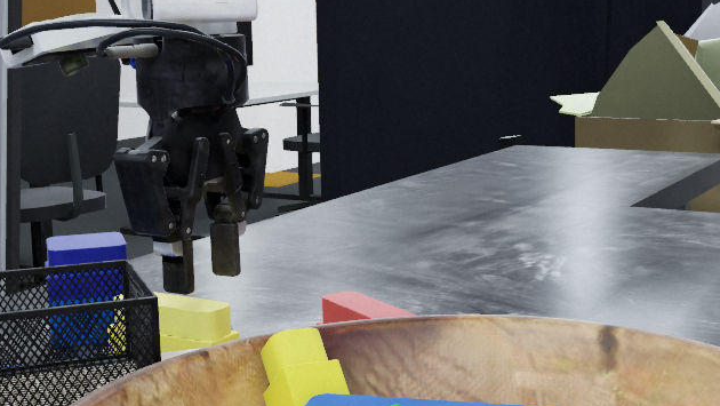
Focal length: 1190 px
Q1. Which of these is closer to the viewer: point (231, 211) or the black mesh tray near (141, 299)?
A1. black mesh tray near (141, 299)

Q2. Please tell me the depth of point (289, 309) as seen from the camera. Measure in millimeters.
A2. 1045

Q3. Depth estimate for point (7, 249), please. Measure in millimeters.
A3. 2419

